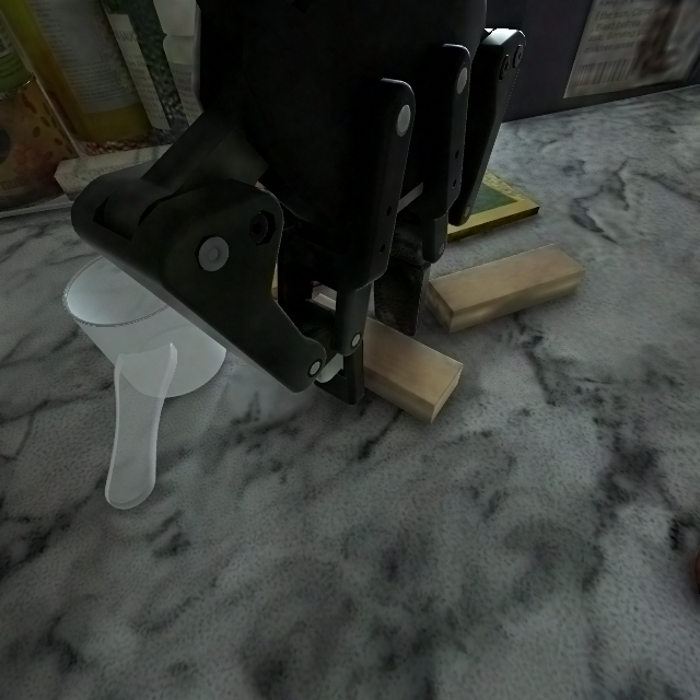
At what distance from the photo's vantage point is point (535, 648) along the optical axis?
105 millimetres

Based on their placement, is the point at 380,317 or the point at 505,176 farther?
the point at 505,176

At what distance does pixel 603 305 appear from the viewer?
0.619 ft

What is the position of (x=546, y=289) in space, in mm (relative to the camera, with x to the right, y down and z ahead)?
(96, -30, 183)

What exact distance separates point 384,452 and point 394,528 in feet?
0.090

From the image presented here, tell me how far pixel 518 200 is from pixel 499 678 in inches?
9.62

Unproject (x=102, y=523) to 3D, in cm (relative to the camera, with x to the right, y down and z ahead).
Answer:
(-8.7, 6.1, 13.0)

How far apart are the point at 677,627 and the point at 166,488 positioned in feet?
0.546

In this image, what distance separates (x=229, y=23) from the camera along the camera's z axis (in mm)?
56

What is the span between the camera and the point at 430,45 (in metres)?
0.081

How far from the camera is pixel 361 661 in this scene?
0.341ft

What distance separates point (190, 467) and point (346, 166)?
0.121 meters

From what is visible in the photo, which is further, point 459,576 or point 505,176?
point 505,176

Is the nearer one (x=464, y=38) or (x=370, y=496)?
(x=464, y=38)

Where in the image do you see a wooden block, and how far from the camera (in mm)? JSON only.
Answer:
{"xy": [392, 369], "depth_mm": 149}

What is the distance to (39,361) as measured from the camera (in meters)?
0.179

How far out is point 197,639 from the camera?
4.27 inches

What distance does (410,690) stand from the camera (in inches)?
3.93
